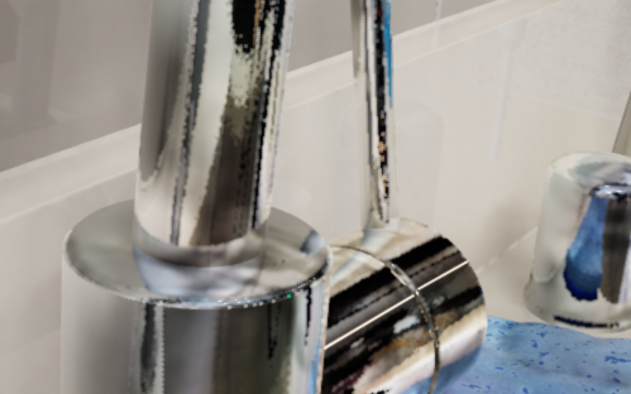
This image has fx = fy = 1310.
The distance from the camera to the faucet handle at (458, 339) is 31.4 centimeters.
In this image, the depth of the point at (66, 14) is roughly 29.9 centimeters.
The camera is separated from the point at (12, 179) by 29.4 centimeters.
